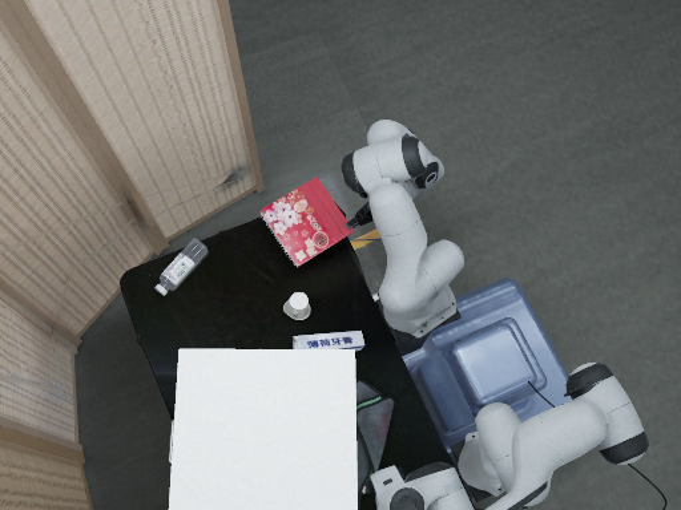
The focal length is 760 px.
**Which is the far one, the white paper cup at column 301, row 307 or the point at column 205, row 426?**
white paper cup at column 301, row 307

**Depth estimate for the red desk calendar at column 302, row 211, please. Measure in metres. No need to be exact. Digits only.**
2.3

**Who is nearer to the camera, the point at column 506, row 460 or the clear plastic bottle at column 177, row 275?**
point at column 506, row 460

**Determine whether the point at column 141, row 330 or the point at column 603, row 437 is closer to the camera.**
point at column 603, row 437

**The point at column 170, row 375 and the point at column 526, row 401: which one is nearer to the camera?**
point at column 170, row 375

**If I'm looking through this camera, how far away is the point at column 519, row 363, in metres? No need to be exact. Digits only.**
2.3

